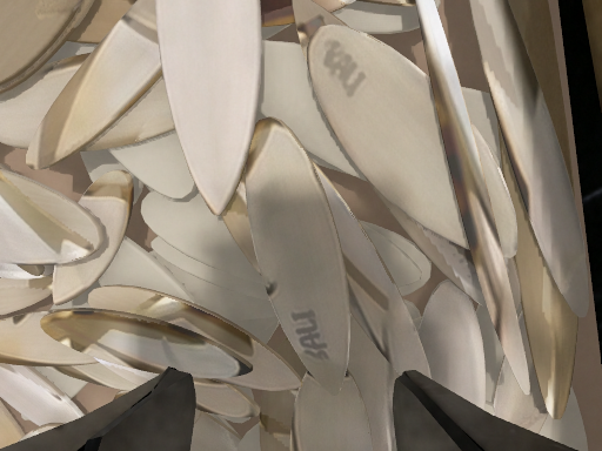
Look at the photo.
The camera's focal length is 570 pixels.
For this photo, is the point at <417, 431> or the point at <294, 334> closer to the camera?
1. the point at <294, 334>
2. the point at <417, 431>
2. the point at <417, 431>
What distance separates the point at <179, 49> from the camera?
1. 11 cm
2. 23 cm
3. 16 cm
3. 16 cm
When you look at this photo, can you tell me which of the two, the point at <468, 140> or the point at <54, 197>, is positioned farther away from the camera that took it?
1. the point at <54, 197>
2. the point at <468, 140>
1. the point at <54, 197>
